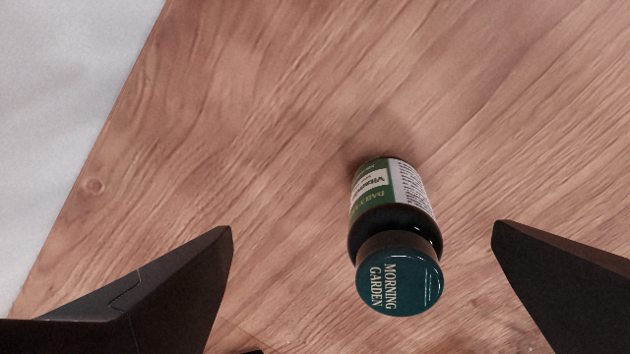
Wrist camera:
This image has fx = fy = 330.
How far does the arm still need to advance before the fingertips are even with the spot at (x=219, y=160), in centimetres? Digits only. 15
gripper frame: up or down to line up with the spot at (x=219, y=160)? down
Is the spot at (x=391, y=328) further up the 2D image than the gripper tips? no
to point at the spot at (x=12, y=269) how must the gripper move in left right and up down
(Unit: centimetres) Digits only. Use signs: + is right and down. -30, 13
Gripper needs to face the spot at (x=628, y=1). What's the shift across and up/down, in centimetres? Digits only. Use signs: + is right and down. 15, -9
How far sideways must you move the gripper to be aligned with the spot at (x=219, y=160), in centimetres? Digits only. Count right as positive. -9
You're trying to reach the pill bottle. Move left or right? right
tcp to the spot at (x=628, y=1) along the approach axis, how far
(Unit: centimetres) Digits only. 11
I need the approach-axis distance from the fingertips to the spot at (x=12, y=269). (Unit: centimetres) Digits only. 16
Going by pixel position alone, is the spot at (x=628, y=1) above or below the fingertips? above
